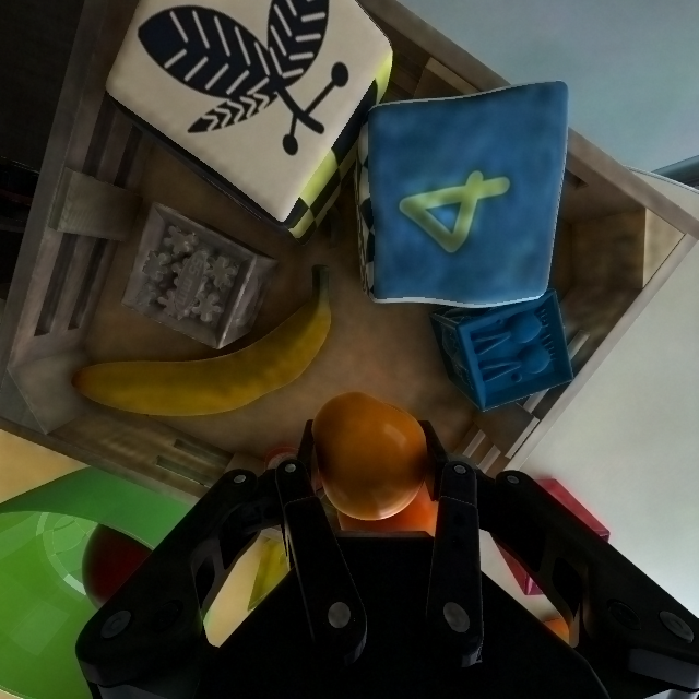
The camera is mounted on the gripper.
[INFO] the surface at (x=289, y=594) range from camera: 7.3 cm
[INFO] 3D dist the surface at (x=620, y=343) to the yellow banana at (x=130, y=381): 34.3 cm
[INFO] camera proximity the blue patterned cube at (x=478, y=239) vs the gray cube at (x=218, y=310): the blue patterned cube
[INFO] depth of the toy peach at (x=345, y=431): 12.4 cm
